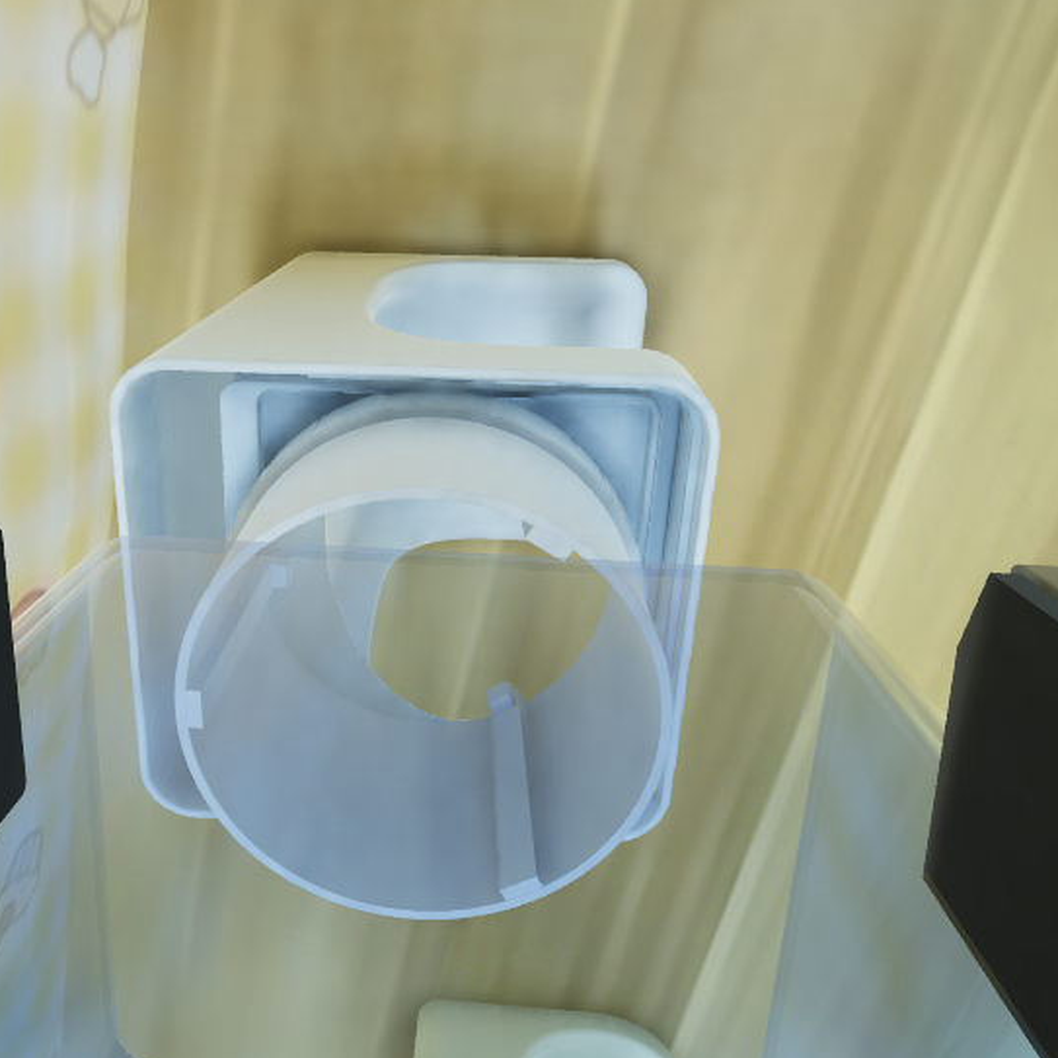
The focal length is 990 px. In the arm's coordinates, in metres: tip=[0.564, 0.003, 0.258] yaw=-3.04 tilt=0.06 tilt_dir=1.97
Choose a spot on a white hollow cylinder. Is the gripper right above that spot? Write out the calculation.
White hollow cylinder: pixel (560, 493)
Spot straight below the gripper: (470, 261)
Gap right in the picture: about 0.016 m
Gap up in the picture: about -0.017 m
Picture right, in the arm's axes = (cos(yaw), sin(yaw)) = (cos(-3.04), sin(-3.04)) = (-0.995, -0.101)
Picture up, in the arm's axes = (-sin(yaw), cos(yaw)) = (0.101, -0.995)
Move = gap right * picture right + gap up * picture up = 0.016 * (-0.995, -0.101) + (-0.017) * (0.101, -0.995) = (-0.018, 0.015) m
New position = tip + move = (0.564, 0.003) + (-0.018, 0.015) = (0.546, 0.018) m
Length of the move = sqrt((-0.018)^2 + 0.015^2) = 0.023 m
Lined up (within 0.02 m)? 0.023 >= 0.02, so no
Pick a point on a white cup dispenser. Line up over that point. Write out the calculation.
White cup dispenser: pixel (523, 322)
Spot straight below the gripper: (470, 261)
Gap right in the picture: about 0.020 m
Gap up in the picture: about -0.021 m
Picture right, in the arm's axes = (cos(yaw), sin(yaw)) = (cos(-3.04), sin(-3.04)) = (-0.995, -0.101)
Picture up, in the arm's axes = (-sin(yaw), cos(yaw)) = (0.101, -0.995)
Move = gap right * picture right + gap up * picture up = 0.020 * (-0.995, -0.101) + (-0.021) * (0.101, -0.995) = (-0.022, 0.019) m
New position = tip + move = (0.564, 0.003) + (-0.022, 0.019) = (0.542, 0.022) m
Length of the move = sqrt((-0.022)^2 + 0.019^2) = 0.029 m
Lined up to begin with (within 0.02 m)? 0.029 >= 0.02, so no
